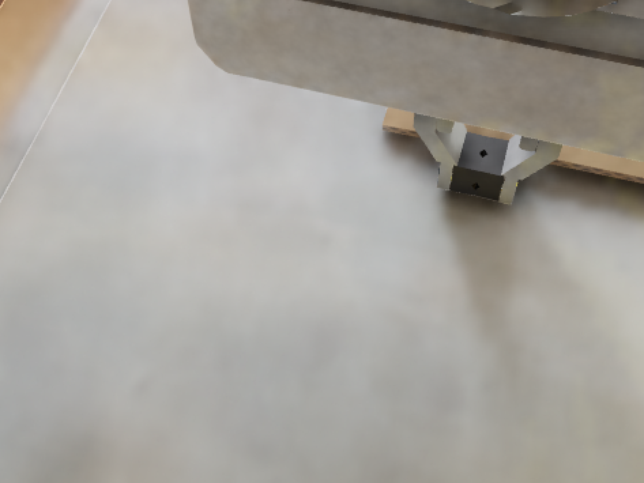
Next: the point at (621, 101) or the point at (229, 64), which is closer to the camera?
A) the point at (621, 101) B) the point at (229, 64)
A
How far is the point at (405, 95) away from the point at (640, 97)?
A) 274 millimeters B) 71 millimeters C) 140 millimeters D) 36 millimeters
B
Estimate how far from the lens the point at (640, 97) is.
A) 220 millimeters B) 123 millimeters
A
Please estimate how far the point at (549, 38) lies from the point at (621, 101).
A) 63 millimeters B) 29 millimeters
B
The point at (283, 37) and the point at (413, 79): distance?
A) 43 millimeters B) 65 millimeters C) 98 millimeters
A
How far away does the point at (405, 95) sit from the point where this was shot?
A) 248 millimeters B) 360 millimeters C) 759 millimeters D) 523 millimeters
A
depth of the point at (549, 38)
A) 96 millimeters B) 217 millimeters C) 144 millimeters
B
